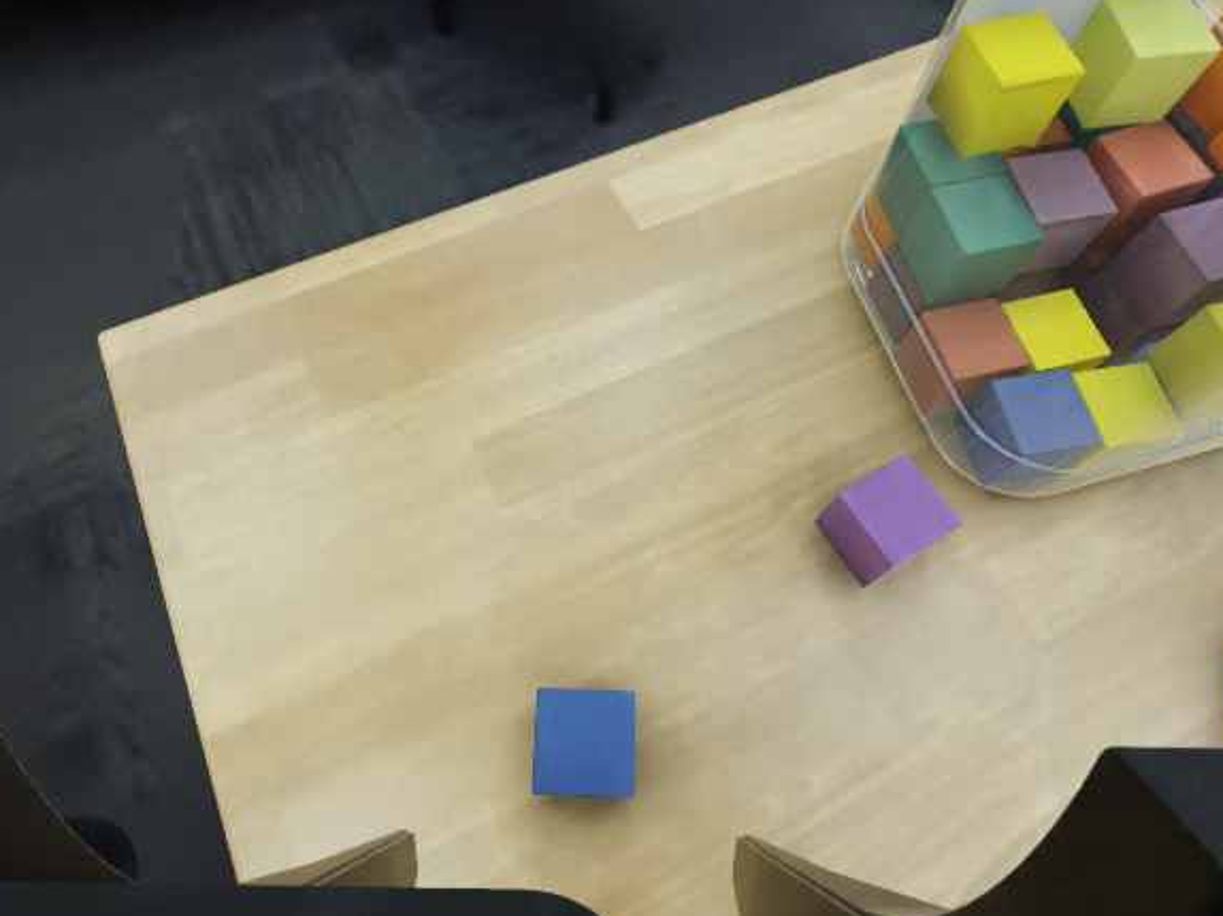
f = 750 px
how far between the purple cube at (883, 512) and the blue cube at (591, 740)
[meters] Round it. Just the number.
0.10
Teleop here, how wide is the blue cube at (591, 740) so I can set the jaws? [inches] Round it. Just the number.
1
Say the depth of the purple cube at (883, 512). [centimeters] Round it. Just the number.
21
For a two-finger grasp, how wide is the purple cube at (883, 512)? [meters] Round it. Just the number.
0.03
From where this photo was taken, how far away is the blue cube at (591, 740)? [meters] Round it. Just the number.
0.19
